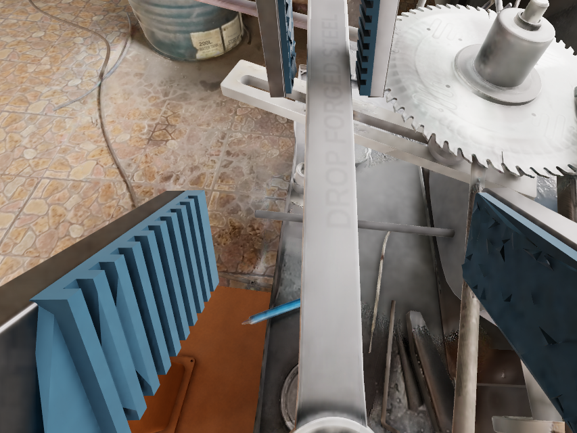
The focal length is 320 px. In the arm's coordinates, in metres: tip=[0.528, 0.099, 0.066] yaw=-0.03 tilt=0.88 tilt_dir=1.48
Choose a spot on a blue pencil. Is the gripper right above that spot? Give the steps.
Blue pencil: at (274, 312)
Spot straight below the gripper: (331, 267)
Offset right in the image ≈ -0.046 m
Offset up in the image ≈ 0.056 m, after correcting for the viewing angle (in raw pixels, the point is below the landing spot)
Image right, in the arm's axes = (cos(yaw), sin(yaw)) = (cos(-0.03), sin(-0.03)) = (1.000, -0.030)
Image up, in the arm's axes = (-sin(yaw), cos(yaw)) = (0.030, 1.000)
Move = offset right × image right + offset up × image up = -0.046 × (1.000, -0.030) + 0.056 × (0.030, 1.000) = (-0.044, 0.057) m
New position = tip + move = (0.528, 0.099) + (-0.044, 0.057) = (0.484, 0.156) m
Distance to move = √((-0.044)² + 0.057²) = 0.072 m
Lined up (within 0.02 m)? 0.072 ≥ 0.02, so no
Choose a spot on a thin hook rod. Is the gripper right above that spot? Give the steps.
Thin hook rod: at (383, 251)
Spot straight below the gripper: (331, 267)
Offset right in the image ≈ 0.106 m
Offset up in the image ≈ 0.153 m
Image right, in the arm's axes = (cos(yaw), sin(yaw)) = (cos(-0.03), sin(-0.03)) = (1.000, -0.030)
Image up, in the arm's axes = (-sin(yaw), cos(yaw)) = (0.030, 1.000)
Move = offset right × image right + offset up × image up = 0.106 × (1.000, -0.030) + 0.153 × (0.030, 1.000) = (0.111, 0.150) m
New position = tip + move = (0.528, 0.099) + (0.111, 0.150) = (0.639, 0.249) m
Distance to move = √(0.111² + 0.150²) = 0.187 m
Lined up (within 0.02 m)? 0.187 ≥ 0.02, so no
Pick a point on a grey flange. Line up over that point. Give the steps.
Grey flange: at (465, 70)
Spot straight below the gripper: (331, 267)
Offset right in the image ≈ 0.118 m
Offset up in the image ≈ 0.200 m
Image right, in the arm's axes = (cos(yaw), sin(yaw)) = (cos(-0.03), sin(-0.03)) = (1.000, -0.030)
Image up, in the arm's axes = (-sin(yaw), cos(yaw)) = (0.030, 1.000)
Move = offset right × image right + offset up × image up = 0.118 × (1.000, -0.030) + 0.200 × (0.030, 1.000) = (0.124, 0.196) m
New position = tip + move = (0.528, 0.099) + (0.124, 0.196) = (0.652, 0.295) m
Distance to move = √(0.124² + 0.196²) = 0.232 m
Lined up to begin with (within 0.02 m)? 0.232 ≥ 0.02, so no
